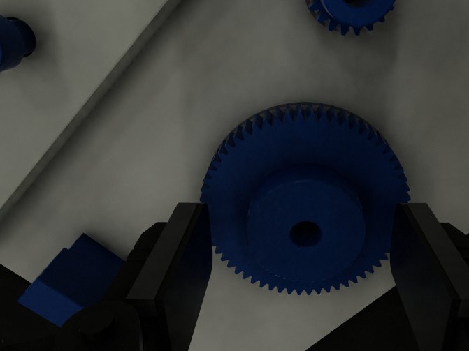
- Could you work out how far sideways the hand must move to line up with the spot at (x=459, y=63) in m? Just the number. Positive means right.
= 0.044
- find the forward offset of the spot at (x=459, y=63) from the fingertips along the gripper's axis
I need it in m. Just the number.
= 0.025
